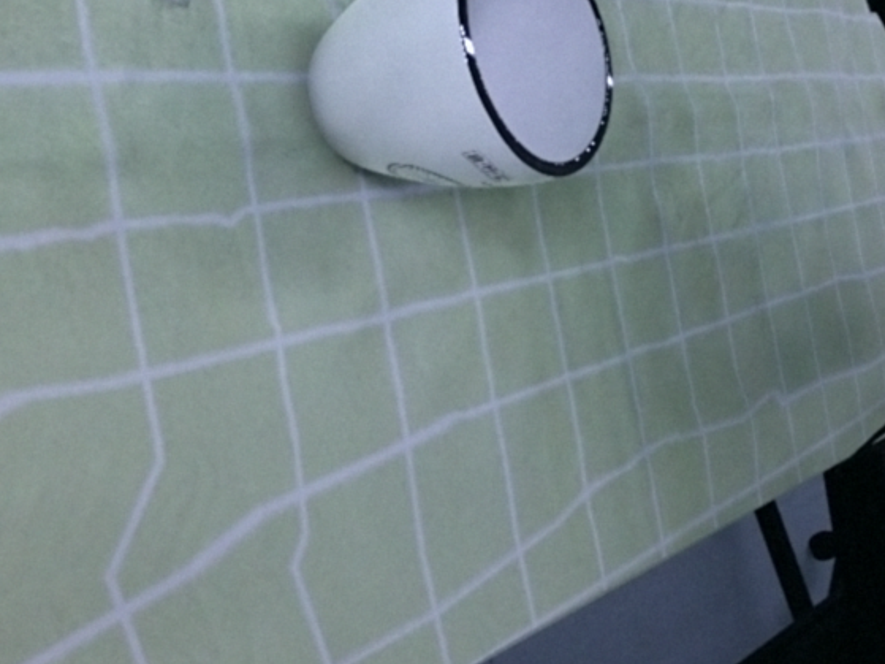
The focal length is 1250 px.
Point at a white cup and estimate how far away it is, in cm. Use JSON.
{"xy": [488, 108], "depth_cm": 33.3}
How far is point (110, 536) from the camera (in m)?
0.31
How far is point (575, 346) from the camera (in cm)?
48.5
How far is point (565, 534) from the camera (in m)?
0.46
